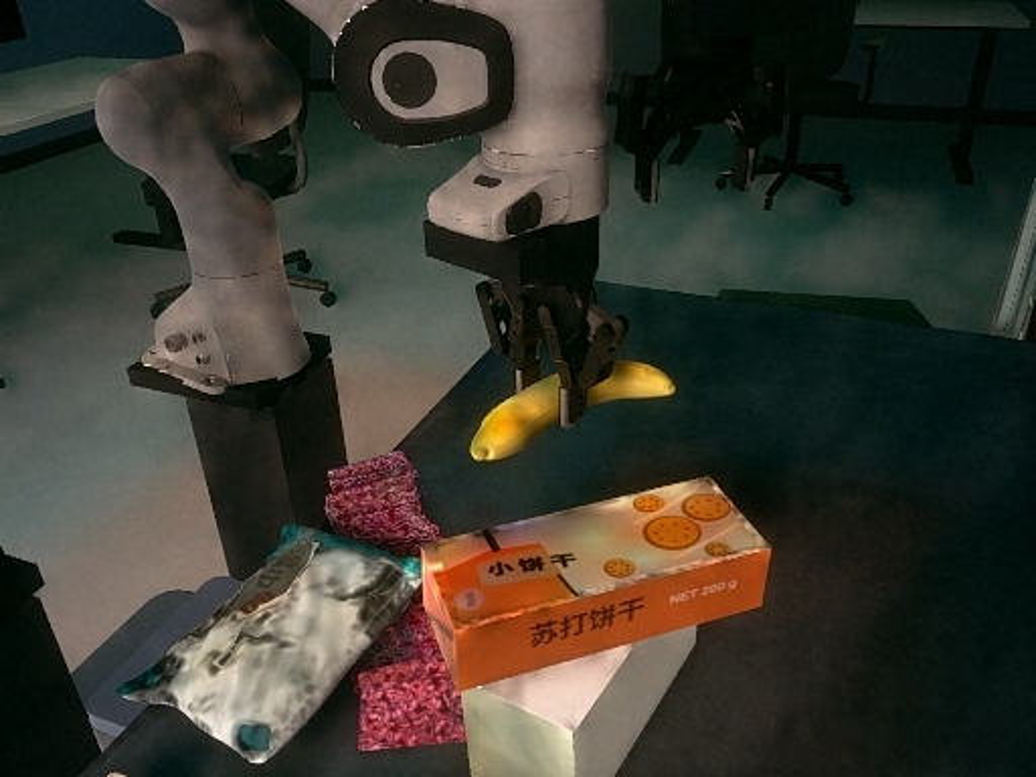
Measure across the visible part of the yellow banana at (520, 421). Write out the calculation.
True size ≈ 3.7 cm
Endpoints: (504, 400), (533, 438)
Size in pixels = √((533 - 504)² + (438 - 400)²) = 48 px
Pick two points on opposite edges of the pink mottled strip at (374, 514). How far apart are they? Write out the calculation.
True size ≈ 8.9 cm
Endpoints: (333, 523), (420, 504)
Size in pixels = √((420 - 333)² + (523 - 504)²) = 89 px
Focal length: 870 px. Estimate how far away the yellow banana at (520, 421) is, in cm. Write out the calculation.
Distance from the camera = focal length · true size / size in pixels = 870 · 3.7 / 48 = 67.1 cm
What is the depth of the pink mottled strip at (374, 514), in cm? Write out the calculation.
Distance from the camera = focal length · true size / size in pixels = 870 · 8.9 / 89 = 87.0 cm
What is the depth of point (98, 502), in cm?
213.6
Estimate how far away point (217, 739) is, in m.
0.658
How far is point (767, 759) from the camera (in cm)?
63.1
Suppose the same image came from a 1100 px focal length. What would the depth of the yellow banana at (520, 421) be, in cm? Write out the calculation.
Distance from the camera = focal length · true size / size in pixels = 1100 · 3.7 / 48 = 84.8 cm
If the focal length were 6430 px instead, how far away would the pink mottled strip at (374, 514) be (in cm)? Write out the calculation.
Distance from the camera = focal length · true size / size in pixels = 6430 · 8.9 / 89 = 643.0 cm
